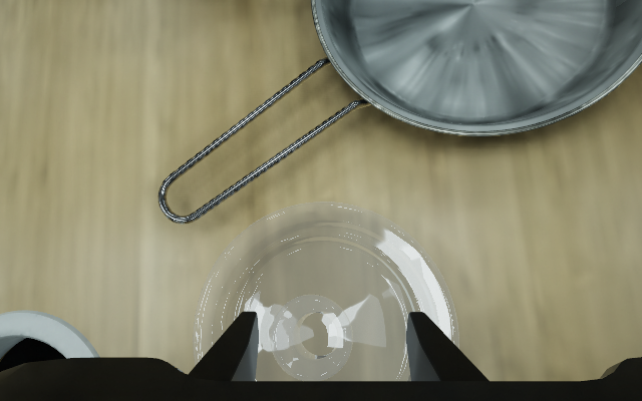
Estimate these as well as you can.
State the distance between the gripper fingertips and the silver pan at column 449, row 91. Answer in millimeters. Tell me briefly.
=> 102 mm, roughly.
Does point column 193, row 247 appear on the left or right relative to the tool tip? Tell me briefly.
=> Left, no doubt.
Would a 300 mm advance of the TCP along its approach vector fall short of point column 121, row 70? Answer yes or no.
=> no
side-to-side offset of point column 121, row 70 from fingertips
Answer in millimeters. Tell me briefly.
=> Maybe 94 mm left.
Say how far the tool tip is from point column 22, row 83. Answer in millimeters. Tell me briefly.
=> Estimated at 194 mm.
What's the camera's distance to point column 193, row 247 in millimeters? Tell me briefly.
=> The depth is 188 mm.
